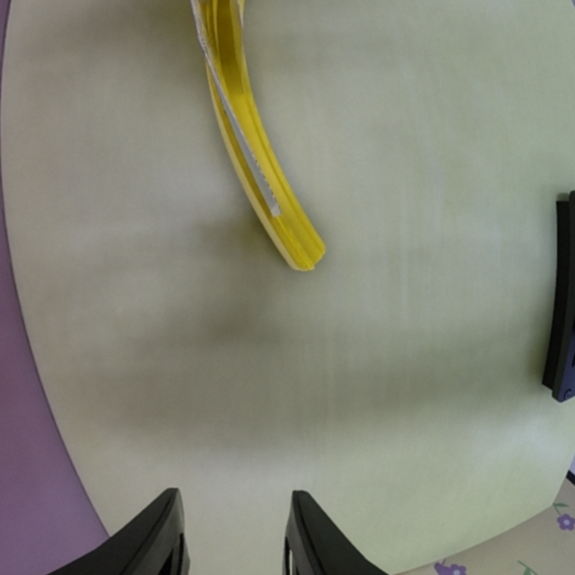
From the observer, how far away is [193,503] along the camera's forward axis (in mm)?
245

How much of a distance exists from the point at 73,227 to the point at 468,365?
320 millimetres

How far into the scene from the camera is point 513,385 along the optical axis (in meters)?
0.268

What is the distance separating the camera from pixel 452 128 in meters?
0.216

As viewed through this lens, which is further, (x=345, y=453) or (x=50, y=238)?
(x=345, y=453)

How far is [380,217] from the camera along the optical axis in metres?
0.221

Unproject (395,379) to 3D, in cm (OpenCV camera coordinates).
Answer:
(8.4, 7.0, 24.6)

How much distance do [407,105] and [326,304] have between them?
15.5 centimetres

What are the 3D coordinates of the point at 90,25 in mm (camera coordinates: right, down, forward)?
(-135, -196, 166)

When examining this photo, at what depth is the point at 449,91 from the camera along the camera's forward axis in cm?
21.1

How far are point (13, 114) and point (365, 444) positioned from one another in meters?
0.380

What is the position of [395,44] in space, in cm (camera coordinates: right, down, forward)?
(8.5, -17.9, 19.9)

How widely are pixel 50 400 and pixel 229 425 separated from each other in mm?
147

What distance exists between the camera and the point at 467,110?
0.215 m

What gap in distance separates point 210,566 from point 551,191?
1.637 ft

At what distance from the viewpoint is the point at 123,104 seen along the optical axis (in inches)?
7.23

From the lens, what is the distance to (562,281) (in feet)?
0.807

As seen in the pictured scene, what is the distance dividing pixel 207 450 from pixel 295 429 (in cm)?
7.1

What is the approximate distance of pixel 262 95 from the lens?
0.196m

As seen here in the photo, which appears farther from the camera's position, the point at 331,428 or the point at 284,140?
the point at 331,428

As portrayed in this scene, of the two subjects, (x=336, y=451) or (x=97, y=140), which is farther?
(x=336, y=451)
